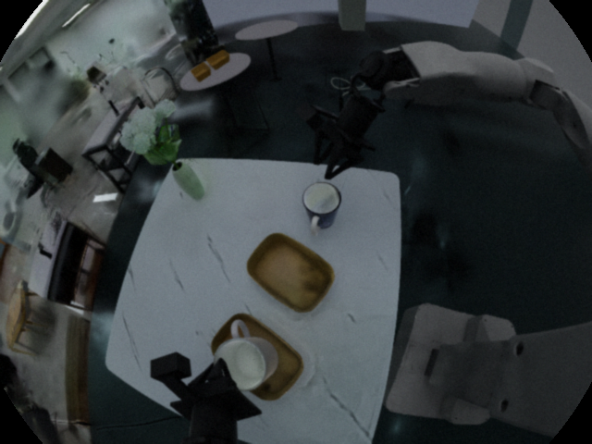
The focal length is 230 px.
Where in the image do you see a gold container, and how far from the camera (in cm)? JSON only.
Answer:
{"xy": [285, 276], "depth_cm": 48.5}

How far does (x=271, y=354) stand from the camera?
0.336m

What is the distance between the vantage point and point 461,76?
249mm

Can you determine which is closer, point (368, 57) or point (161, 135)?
point (368, 57)

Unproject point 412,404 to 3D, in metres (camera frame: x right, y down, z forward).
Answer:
(0.482, 0.758, 0.666)

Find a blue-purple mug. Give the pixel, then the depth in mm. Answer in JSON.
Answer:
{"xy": [325, 196], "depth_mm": 509}

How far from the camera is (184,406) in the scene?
20.3 cm

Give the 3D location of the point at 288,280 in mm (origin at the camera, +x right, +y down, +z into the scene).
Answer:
(-17, 124, 480)

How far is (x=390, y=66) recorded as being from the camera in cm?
27.1

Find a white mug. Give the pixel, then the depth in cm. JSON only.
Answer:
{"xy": [253, 368], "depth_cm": 35.7}

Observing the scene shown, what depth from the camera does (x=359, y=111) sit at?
13.26 inches

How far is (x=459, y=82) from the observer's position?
26.3cm

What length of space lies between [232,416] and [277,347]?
0.211 metres

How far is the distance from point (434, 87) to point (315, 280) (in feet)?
1.405

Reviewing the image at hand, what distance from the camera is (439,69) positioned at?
9.97 inches

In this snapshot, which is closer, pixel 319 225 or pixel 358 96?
pixel 358 96

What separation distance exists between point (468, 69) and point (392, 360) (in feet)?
3.593

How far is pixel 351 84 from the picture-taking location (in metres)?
0.321

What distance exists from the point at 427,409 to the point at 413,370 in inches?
8.53

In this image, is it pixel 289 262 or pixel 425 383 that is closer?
pixel 289 262

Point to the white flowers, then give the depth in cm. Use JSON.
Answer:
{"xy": [147, 118], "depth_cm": 36.9}

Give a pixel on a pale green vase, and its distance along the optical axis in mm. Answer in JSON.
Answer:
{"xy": [190, 178], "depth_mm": 528}
